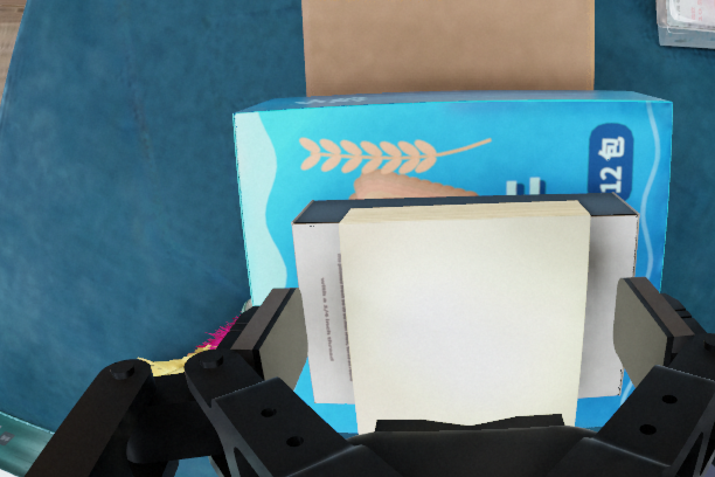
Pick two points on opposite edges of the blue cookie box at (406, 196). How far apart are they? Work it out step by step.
Actual span ≈ 16.0 cm
Edge pixels: (239, 202), (669, 187)
Span in the image = √((669 − 239)² + (202 − 187)²) = 430 px
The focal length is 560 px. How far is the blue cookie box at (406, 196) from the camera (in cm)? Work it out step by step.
Depth = focal length × actual span / span in the image = 560 × 16.0 / 430 = 20.8 cm
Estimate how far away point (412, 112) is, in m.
0.193
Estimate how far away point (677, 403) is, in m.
0.077
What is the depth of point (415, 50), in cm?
23.6
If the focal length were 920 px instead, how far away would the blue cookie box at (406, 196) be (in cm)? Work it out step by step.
Depth = focal length × actual span / span in the image = 920 × 16.0 / 430 = 34.2 cm
